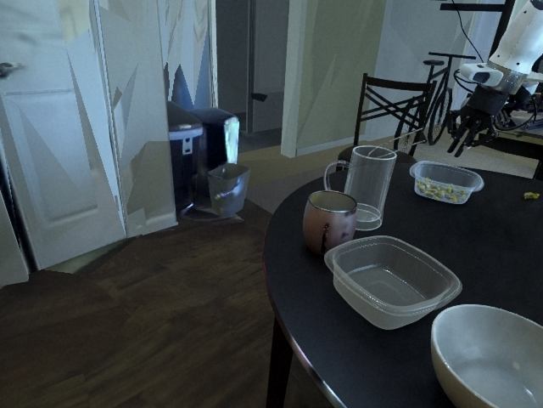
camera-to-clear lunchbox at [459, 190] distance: 85.8 cm
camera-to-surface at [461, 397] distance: 34.8 cm
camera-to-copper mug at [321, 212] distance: 60.5 cm
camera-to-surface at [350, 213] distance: 60.9 cm
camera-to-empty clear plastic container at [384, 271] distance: 62.1 cm
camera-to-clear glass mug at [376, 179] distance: 69.7 cm
